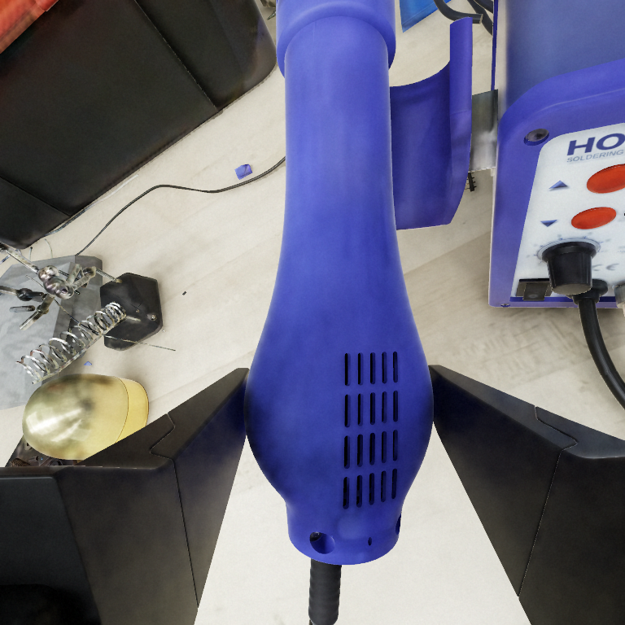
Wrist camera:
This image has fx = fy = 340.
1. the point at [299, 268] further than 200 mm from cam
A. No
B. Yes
A
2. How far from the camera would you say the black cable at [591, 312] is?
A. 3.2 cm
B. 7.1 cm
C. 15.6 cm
C
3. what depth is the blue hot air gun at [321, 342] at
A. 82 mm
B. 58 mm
A
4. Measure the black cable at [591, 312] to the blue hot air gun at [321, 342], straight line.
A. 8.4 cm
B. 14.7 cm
B
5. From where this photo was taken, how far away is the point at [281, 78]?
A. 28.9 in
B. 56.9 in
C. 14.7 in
C
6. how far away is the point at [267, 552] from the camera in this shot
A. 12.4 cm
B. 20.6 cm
B
